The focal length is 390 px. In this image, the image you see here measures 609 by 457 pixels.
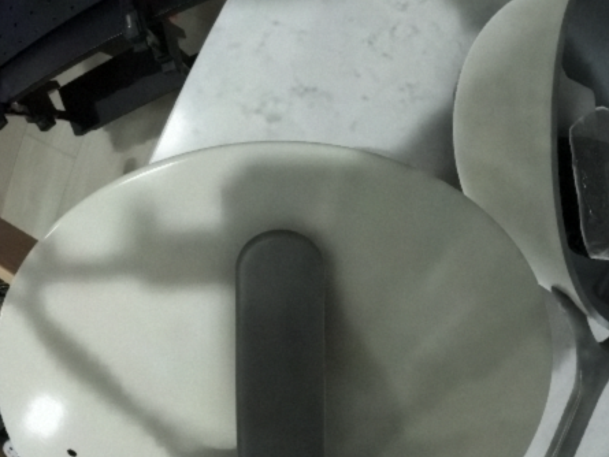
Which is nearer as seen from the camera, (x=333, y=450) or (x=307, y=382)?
(x=307, y=382)

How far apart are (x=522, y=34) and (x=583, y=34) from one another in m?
0.15

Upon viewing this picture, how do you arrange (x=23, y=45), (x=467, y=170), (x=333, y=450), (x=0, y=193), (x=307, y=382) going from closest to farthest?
1. (x=307, y=382)
2. (x=333, y=450)
3. (x=467, y=170)
4. (x=23, y=45)
5. (x=0, y=193)

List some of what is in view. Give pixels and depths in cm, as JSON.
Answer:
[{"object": "white lid", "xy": [374, 319], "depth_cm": 10.2}]

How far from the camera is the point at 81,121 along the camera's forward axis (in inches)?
21.04

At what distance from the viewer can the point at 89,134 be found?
109.5 centimetres

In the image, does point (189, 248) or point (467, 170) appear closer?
point (189, 248)

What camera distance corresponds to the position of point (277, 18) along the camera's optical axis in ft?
0.72

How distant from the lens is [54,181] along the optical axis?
111.5 cm

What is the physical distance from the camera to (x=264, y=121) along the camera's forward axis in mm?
233

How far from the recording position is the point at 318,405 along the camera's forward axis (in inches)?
3.41

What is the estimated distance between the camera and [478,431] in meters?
0.12

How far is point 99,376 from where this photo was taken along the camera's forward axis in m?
0.10

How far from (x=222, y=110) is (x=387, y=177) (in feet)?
0.53

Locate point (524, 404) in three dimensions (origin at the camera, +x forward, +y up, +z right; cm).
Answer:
(11.7, -6.3, 8.0)

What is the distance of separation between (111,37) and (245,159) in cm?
37.1

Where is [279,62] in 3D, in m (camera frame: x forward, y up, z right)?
(0.225, 0.101, -0.014)

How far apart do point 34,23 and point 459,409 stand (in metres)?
0.50
